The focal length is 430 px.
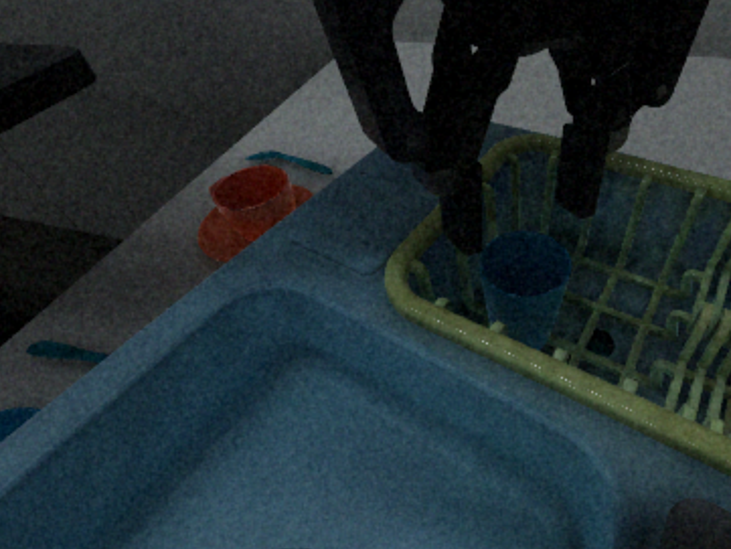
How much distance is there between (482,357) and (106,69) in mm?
1098

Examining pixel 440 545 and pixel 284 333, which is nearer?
pixel 440 545

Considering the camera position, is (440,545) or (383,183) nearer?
(440,545)

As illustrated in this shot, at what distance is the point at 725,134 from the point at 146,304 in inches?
20.93

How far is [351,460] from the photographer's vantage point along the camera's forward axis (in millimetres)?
202

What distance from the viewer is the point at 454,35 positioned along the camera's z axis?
0.14m

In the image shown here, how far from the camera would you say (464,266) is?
214 mm

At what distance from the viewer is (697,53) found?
463 mm

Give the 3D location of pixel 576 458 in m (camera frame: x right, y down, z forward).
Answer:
(0.072, 0.061, 0.132)

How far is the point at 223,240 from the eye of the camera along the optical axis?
15.40 inches

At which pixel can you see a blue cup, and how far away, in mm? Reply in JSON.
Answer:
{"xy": [523, 304], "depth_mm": 171}

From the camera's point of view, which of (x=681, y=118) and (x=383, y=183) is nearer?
(x=383, y=183)

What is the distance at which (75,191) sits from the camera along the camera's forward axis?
1465mm

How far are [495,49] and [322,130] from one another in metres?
0.40

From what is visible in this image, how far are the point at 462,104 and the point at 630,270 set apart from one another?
174mm

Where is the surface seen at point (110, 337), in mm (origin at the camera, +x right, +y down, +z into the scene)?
(-165, 42, 348)

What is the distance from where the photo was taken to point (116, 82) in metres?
1.01

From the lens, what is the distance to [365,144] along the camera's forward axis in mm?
461
